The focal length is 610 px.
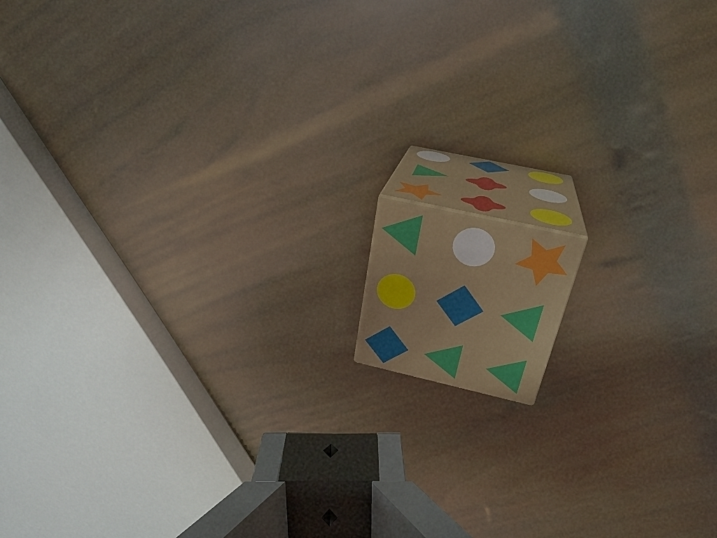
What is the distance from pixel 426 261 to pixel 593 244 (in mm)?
75

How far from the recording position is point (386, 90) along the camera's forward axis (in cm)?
20.2

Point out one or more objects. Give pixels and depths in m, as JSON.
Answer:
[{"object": "cube", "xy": [510, 249], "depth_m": 0.158}]

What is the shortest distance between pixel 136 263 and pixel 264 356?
0.066 m

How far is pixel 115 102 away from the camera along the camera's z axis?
22.7cm

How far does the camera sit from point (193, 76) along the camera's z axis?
0.215 metres

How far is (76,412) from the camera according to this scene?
0.283 metres

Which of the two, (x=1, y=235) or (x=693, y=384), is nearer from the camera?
(x=693, y=384)

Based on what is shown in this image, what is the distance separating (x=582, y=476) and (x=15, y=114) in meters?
0.264

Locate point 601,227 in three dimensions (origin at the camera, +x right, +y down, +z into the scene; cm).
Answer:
(8.1, -1.4, 20.5)

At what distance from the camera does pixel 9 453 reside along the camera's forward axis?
307 mm

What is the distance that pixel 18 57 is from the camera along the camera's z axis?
22.8 centimetres

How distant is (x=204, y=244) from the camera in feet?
0.799

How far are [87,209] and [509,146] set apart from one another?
6.58 inches

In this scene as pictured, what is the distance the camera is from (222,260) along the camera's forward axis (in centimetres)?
24.5

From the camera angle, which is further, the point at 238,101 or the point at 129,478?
the point at 129,478

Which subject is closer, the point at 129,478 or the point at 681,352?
the point at 681,352

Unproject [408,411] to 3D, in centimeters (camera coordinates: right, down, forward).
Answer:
(2.1, 5.9, 25.5)
